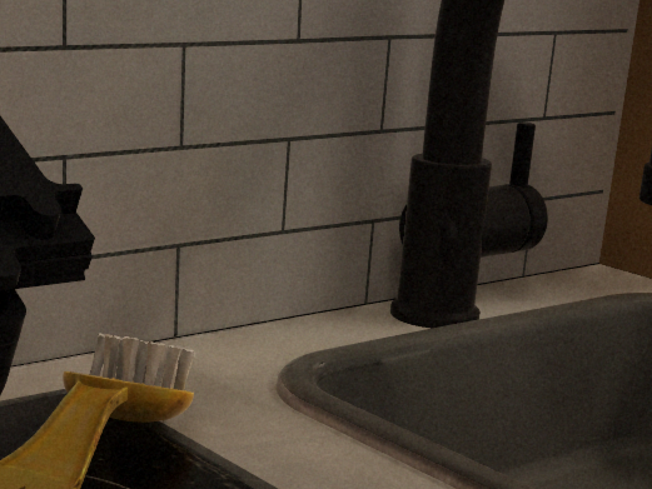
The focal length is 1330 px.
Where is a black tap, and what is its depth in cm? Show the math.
Pixel: (524, 128)
Opposite edges: (519, 122), (531, 248)
Span in pixels = sqrt((531 - 519)**2 + (248 - 122)**2) = 127 px
True span ~ 5.3 cm
Distance = focal length * true span / span in pixels = 1330 * 5.3 / 127 = 55.5 cm
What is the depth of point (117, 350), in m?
0.41
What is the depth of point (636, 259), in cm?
63.6
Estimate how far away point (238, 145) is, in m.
0.50
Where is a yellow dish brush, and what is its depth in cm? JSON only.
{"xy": [44, 464], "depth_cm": 36.9}
